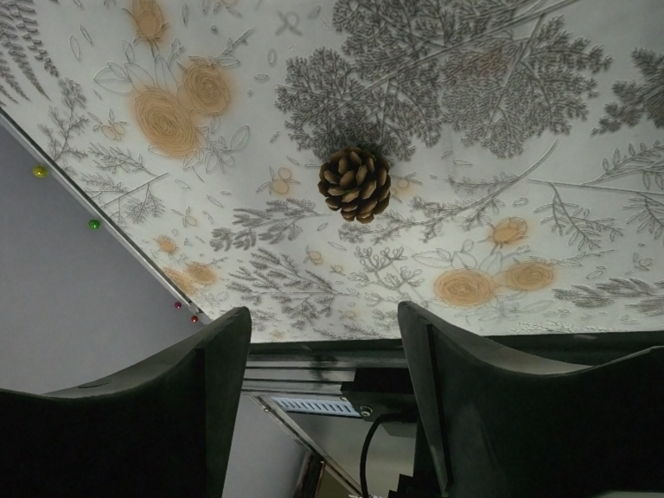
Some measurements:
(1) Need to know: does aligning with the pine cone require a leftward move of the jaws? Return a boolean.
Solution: false
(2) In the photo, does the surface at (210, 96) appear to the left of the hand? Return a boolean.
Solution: true
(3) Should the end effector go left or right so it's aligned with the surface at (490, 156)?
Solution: right
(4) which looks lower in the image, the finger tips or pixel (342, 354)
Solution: pixel (342, 354)
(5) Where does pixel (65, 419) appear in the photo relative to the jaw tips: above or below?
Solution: below
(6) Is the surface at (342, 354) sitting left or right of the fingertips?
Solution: right
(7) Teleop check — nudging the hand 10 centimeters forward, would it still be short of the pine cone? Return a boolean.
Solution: false
